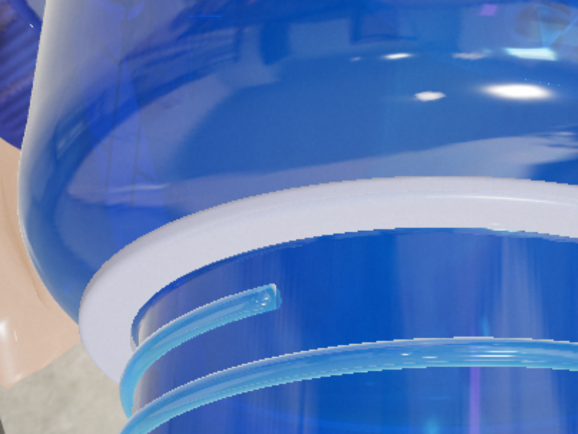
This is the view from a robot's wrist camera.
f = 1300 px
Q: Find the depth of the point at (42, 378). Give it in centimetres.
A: 60.1 cm or so.
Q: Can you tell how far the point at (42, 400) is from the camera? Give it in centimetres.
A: It's 59.6 cm away.
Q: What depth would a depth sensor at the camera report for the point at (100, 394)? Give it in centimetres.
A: Depth: 58.2 cm.
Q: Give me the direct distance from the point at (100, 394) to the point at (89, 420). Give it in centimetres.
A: About 1.2 cm.
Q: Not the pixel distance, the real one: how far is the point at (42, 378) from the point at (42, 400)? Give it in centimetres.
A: The distance is about 1.0 cm.
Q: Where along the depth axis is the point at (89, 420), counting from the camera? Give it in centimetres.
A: Close to 57.9 cm.
